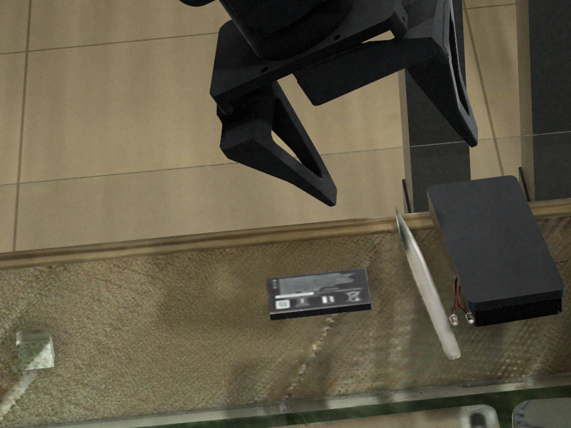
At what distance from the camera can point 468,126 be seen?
1259 millimetres

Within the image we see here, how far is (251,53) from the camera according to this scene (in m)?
1.245

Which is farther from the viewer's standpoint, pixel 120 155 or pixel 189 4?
pixel 120 155

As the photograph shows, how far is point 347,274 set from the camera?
4.428 feet

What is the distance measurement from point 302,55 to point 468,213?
193 millimetres

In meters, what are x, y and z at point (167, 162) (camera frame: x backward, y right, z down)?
(-3.219, -0.149, -0.065)

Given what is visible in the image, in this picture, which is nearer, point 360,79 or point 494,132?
point 360,79

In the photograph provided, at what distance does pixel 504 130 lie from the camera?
321.6cm

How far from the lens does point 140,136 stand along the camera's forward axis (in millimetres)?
3275

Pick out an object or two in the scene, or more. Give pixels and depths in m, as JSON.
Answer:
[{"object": "black phone battery", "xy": [304, 303], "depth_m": 1.331}]

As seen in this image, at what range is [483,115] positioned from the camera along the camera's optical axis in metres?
3.249

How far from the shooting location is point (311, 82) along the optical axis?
1.222 meters

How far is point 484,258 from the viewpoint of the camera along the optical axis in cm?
133.4

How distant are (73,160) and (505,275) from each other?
1961 millimetres

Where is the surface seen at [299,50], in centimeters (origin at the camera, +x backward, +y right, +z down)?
(-121.8, 0.7, -7.8)

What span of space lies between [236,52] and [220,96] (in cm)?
3.2

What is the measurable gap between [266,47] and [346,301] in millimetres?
169

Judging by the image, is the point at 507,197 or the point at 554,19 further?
the point at 554,19
